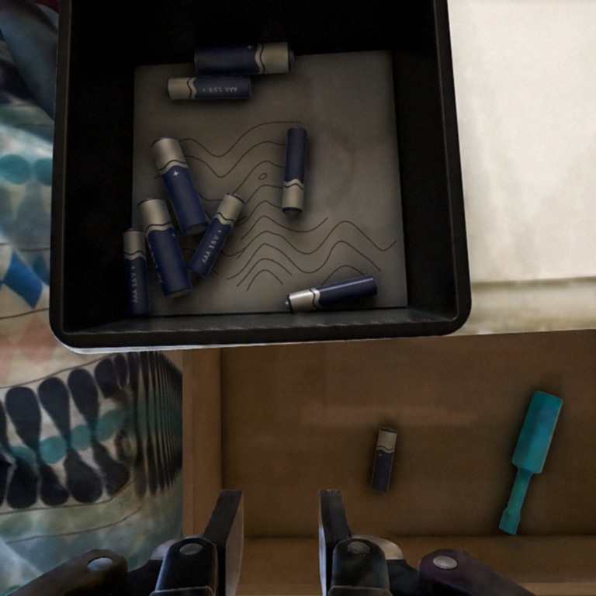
distance from point [209, 501] to the small battery at [229, 213] is roughly 24.0 centimeters
Relative to the camera, the small battery at [229, 213] sits at a depth of 24.2 centimeters.
The difference in camera distance, point [29, 430] minus point [371, 580], is 21.6 centimeters.
The z-distance from the camera to point [292, 87] is 25.9 centimeters.
